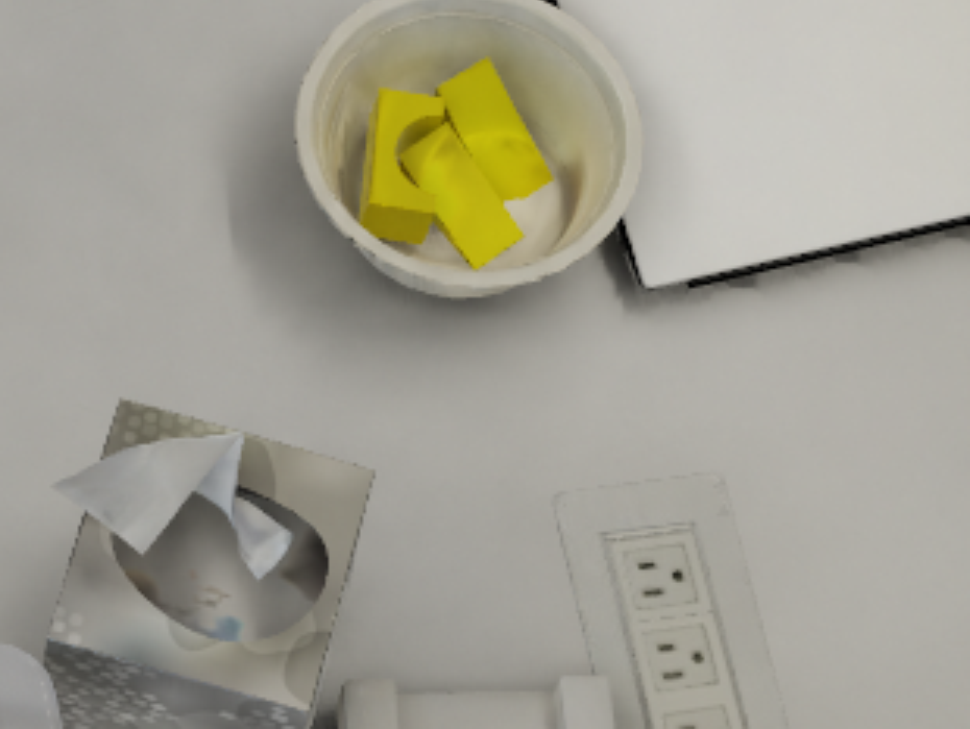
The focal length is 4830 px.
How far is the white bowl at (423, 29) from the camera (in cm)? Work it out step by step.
Physical size ≈ 15.3 cm
Opposite edges: (349, 15), (586, 253)
Apparent size = √((586 − 349)² + (253 − 15)²) = 336 px
Distance = focal length × physical size / apparent size = 4830 × 15.3 / 336 = 219.9 cm
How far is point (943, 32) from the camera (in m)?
2.200
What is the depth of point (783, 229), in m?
2.164
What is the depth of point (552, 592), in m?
2.096
